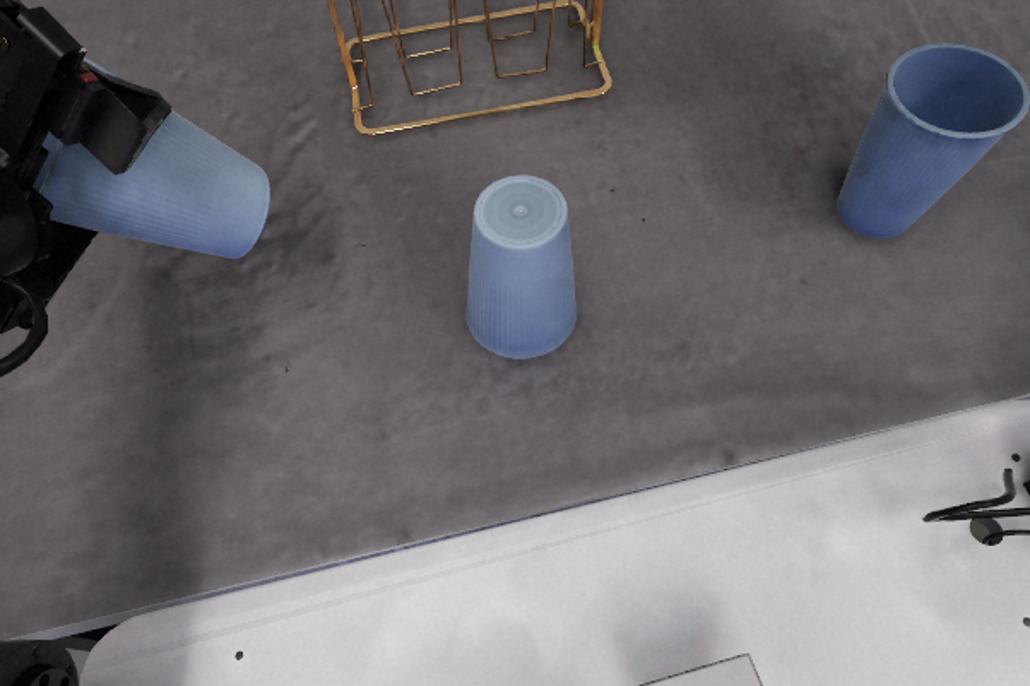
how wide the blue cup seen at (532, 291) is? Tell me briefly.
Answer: Approximately 68 mm.
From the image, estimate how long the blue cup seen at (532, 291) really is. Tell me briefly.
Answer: Roughly 127 mm at its longest.
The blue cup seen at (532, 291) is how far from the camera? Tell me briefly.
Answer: Around 418 mm.
